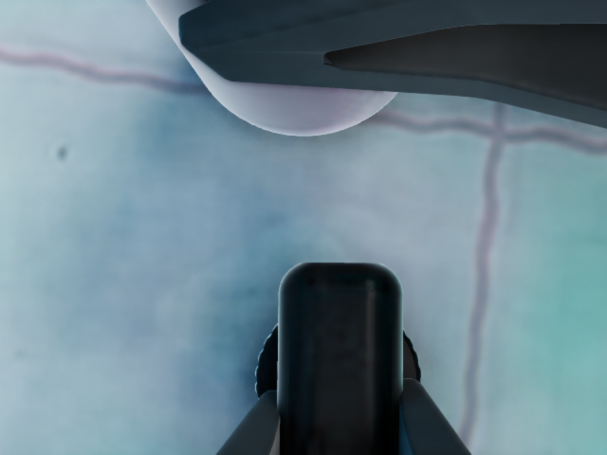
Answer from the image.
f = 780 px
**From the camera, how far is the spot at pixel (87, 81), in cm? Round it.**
16cm

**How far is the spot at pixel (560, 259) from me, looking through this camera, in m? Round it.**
0.15m

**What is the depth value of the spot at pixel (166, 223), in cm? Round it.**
16cm

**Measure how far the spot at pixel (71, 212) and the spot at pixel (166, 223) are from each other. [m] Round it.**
0.02m

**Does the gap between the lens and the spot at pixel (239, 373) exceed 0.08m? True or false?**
true

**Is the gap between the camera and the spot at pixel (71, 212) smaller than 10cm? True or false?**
false

